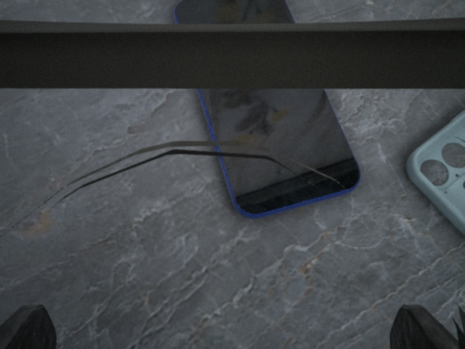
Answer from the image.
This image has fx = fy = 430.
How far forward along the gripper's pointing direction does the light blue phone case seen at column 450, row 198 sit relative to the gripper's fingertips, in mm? About 107 millimetres
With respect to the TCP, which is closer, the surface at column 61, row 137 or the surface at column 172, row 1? The surface at column 61, row 137
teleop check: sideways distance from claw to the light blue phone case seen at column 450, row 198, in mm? Right 121 millimetres
